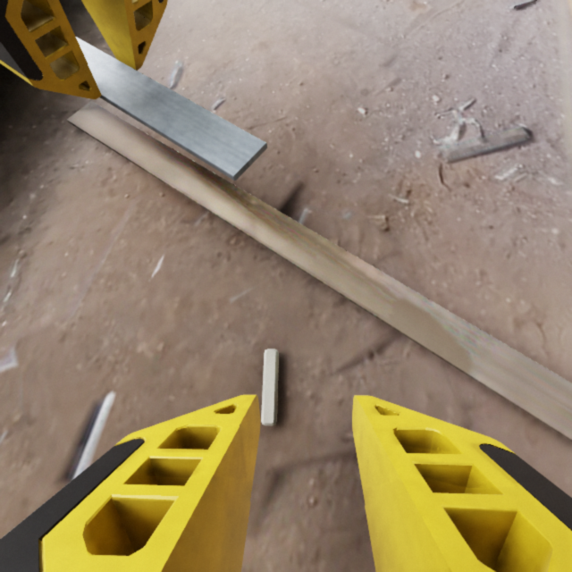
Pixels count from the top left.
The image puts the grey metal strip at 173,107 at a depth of 143mm.
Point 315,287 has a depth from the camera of 160mm.
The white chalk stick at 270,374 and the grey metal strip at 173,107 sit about 140mm from each other.
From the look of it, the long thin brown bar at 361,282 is 156mm from the camera.
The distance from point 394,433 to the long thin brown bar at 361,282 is 97mm.
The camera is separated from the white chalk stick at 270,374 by 139mm.
